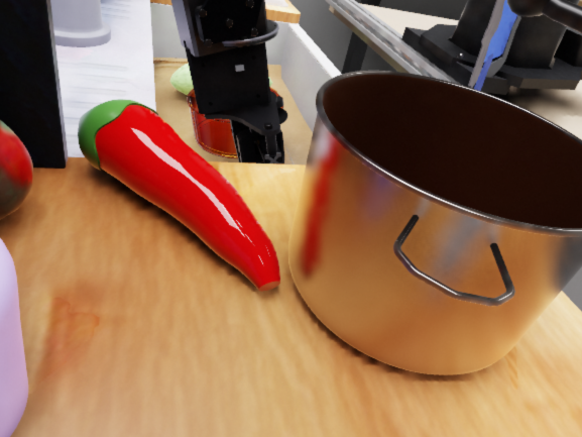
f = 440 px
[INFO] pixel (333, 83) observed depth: 15.2 cm
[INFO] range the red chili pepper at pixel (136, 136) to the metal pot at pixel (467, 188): 14.1 cm
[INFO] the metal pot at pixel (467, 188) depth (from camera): 19.5 cm
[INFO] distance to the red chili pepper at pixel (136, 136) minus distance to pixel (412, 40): -29.5 cm
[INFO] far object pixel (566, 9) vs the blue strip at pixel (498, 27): the blue strip at pixel (498, 27)
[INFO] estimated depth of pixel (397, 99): 18.1 cm
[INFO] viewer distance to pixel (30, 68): 16.4 cm
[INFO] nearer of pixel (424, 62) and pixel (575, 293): pixel (424, 62)
